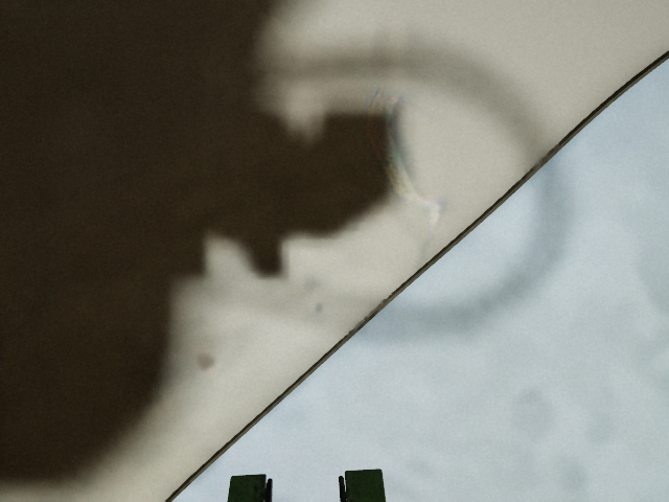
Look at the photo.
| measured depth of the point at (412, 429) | 27.4 cm |
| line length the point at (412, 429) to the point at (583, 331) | 7.1 cm |
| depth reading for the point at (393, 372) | 26.6 cm |
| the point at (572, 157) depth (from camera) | 24.5 cm |
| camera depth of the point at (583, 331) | 26.5 cm |
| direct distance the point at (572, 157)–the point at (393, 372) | 9.6 cm |
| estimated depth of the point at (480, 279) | 25.7 cm |
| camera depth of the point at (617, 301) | 26.2 cm |
